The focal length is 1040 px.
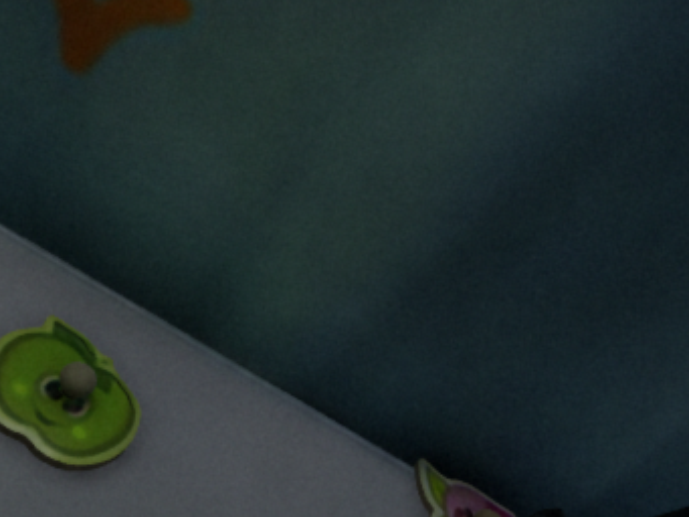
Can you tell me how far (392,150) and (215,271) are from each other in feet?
0.313

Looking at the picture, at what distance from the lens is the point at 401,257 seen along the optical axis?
1.246 feet

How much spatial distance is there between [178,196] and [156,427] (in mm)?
94

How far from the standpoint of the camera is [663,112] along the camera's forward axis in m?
0.335

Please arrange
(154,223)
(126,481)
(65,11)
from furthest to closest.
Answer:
(154,223)
(65,11)
(126,481)

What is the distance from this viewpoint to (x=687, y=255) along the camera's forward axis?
37.7cm

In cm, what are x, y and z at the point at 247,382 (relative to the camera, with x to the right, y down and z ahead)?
(-3.9, 4.9, 41.1)

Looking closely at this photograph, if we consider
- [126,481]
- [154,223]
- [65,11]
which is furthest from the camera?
[154,223]

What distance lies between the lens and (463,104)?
13.89 inches

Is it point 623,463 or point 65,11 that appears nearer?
point 65,11

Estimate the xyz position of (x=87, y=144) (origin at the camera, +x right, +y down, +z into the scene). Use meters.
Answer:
(-0.100, -0.045, 0.406)

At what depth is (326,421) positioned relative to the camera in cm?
42.0

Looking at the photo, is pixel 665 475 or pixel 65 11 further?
pixel 665 475

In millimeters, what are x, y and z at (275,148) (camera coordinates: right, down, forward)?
(-26, -41, 391)

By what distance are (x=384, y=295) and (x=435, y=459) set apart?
92mm

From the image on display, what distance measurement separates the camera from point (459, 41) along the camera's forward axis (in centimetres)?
34.8

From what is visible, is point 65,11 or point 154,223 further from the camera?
point 154,223

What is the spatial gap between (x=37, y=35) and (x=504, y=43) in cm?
16.9

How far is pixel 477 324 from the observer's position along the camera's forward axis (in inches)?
15.53

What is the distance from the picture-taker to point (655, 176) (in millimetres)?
354

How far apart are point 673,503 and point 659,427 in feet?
0.144

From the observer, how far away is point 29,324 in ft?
1.216

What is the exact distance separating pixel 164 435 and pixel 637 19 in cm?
20.8
